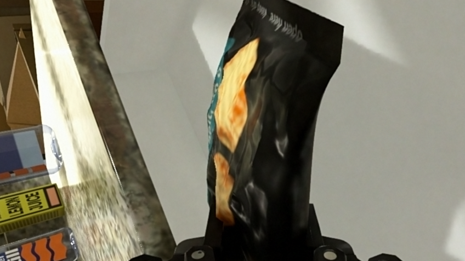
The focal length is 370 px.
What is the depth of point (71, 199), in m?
0.51
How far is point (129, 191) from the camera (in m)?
0.25
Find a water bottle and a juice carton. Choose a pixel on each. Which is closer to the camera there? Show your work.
Water bottle: pixel (1, 160), depth: about 43.4 cm
Juice carton: pixel (51, 207), depth: about 60.7 cm
Depths: 43.4 < 60.7
Answer: water bottle
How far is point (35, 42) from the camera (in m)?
0.41
